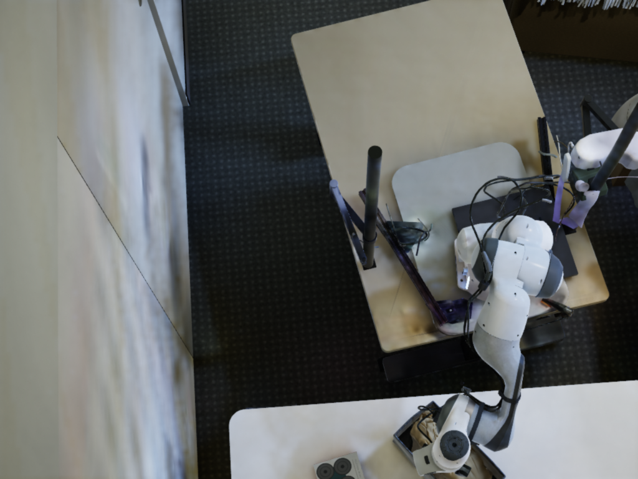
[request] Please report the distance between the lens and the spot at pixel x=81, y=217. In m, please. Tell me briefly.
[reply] Roughly 2.42 m from the viewpoint.
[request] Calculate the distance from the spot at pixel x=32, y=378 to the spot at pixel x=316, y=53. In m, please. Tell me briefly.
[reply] They're about 2.04 m apart.
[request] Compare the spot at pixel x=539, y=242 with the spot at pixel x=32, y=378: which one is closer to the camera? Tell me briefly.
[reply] Going with the spot at pixel x=32, y=378.
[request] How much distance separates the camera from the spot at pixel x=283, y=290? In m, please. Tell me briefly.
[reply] Around 4.21 m.
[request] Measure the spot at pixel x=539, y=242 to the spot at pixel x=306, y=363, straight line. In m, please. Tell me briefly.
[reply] About 1.54 m, straight-line.
